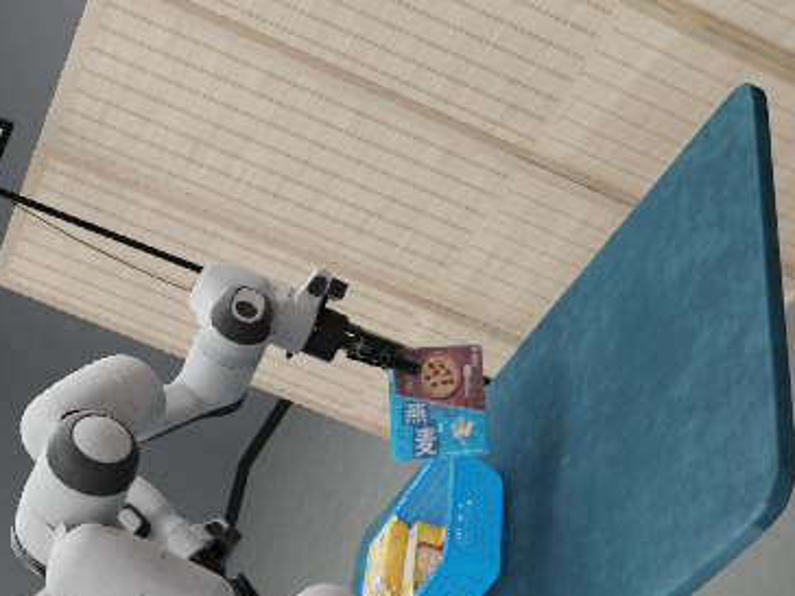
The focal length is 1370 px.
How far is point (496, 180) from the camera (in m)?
2.865
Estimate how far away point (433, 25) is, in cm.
256.2
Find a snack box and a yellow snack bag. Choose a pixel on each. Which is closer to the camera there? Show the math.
Snack box: at (442, 391), depth ≈ 200.3 cm
Yellow snack bag: at (378, 559), depth ≈ 222.2 cm
Compare the depths: 200.3 < 222.2
Answer: snack box
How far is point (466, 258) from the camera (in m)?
3.042
